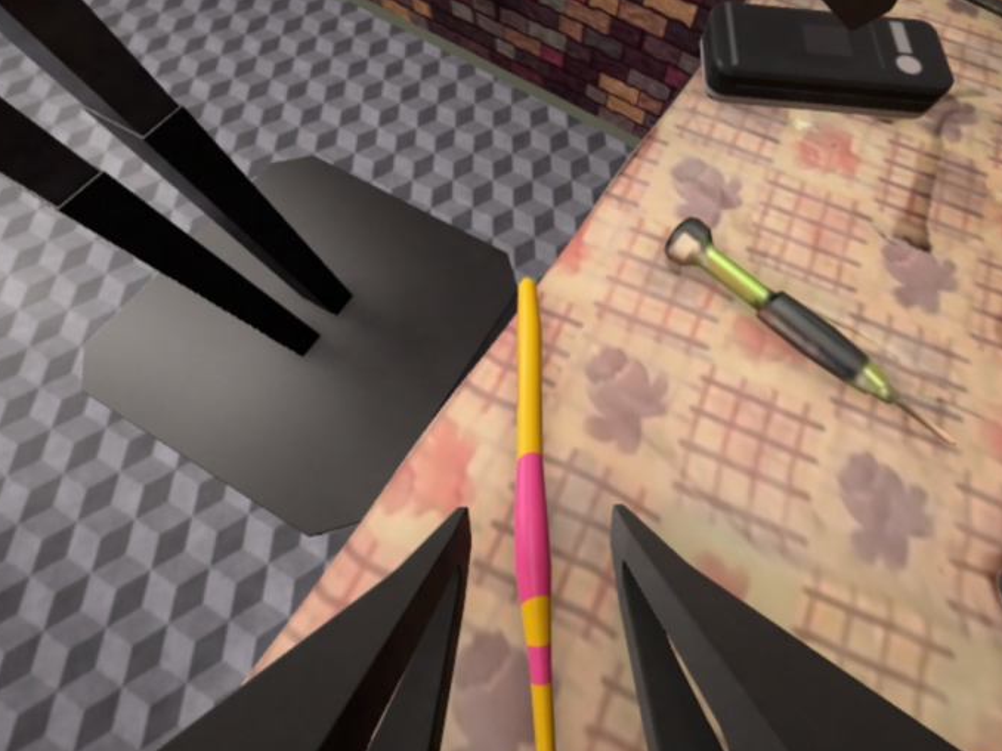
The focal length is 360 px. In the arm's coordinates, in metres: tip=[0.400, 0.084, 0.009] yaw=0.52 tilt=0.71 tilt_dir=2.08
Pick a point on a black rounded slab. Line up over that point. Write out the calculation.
Black rounded slab: at (887, 40)
Spot straight below the gripper: (540, 520)
Offset right in the image ≈ 0.178 m
Offset up in the image ≈ 0.226 m
Image right, in the arm's axes = (cos(yaw), sin(yaw)) = (cos(0.52), sin(0.52)) = (0.868, 0.497)
Image up, in the arm's axes = (-sin(yaw), cos(yaw)) = (-0.497, 0.868)
Move = offset right × image right + offset up × image up = 0.178 × (0.868, 0.497) + 0.226 × (-0.497, 0.868) = (0.042, 0.285) m
Target = tip + move = (0.400, 0.084) + (0.042, 0.285) = (0.442, 0.369) m
Distance to move = √(0.042² + 0.285²) = 0.288 m
Lined up to begin with (within 0.02 m)? 0.288 ≥ 0.02, so no
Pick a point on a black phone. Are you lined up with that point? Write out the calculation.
Black phone: at (881, 105)
Spot straight below the gripper: (540, 520)
Offset right in the image ≈ 0.176 m
Offset up in the image ≈ 0.195 m
Image right, in the arm's axes = (cos(yaw), sin(yaw)) = (cos(0.52), sin(0.52)) = (0.868, 0.497)
Image up, in the arm's axes = (-sin(yaw), cos(yaw)) = (-0.497, 0.868)
Move = offset right × image right + offset up × image up = 0.176 × (0.868, 0.497) + 0.195 × (-0.497, 0.868) = (0.056, 0.257) m
Target = tip + move = (0.400, 0.084) + (0.056, 0.257) = (0.456, 0.341) m
Distance to move = √(0.056² + 0.257²) = 0.263 m
Lined up (within 0.02 m)? 0.263 ≥ 0.02, so no
